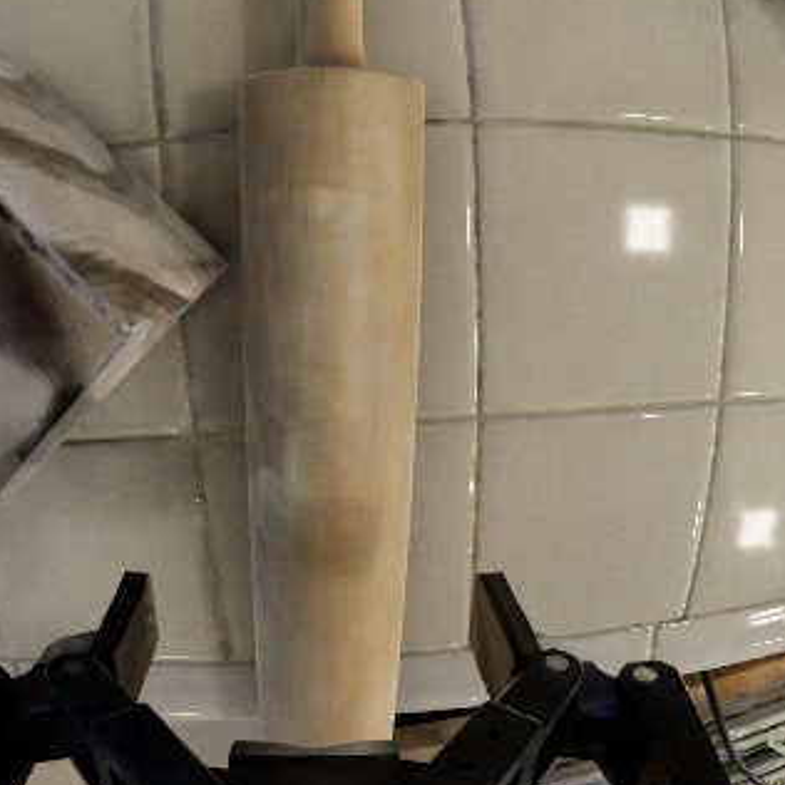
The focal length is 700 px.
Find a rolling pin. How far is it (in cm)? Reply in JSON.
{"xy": [331, 515], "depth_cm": 21.5}
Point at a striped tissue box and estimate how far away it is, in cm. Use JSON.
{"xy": [3, 234], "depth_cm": 11.6}
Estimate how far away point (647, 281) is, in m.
0.25
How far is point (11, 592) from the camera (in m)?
0.29
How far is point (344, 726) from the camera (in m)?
0.25
